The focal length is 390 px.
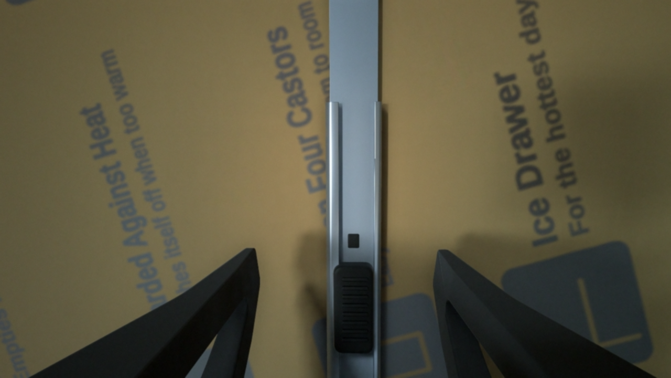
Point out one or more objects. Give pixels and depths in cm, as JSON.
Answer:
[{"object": "silver box cutter", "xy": [353, 121], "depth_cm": 13.1}]

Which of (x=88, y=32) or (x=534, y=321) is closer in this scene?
(x=534, y=321)

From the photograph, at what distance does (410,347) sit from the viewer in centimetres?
14.0

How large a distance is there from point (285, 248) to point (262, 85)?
0.190ft

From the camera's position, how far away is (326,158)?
0.131 meters

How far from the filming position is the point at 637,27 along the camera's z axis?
0.419ft

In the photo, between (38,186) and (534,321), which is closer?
(534,321)

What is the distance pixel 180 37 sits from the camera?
0.134 m

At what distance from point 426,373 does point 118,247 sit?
0.122m

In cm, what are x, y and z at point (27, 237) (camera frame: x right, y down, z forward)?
(-11.4, 1.8, 14.3)

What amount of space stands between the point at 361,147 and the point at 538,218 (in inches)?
2.61

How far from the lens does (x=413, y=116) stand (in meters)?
0.133

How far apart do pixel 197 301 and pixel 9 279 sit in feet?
0.381

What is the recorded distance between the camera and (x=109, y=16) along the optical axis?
0.135 metres

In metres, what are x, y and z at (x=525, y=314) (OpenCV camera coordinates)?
(0.035, 0.023, 0.072)

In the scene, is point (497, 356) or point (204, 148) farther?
point (204, 148)

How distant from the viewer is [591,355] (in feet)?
0.194

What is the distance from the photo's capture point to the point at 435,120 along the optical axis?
0.436 feet
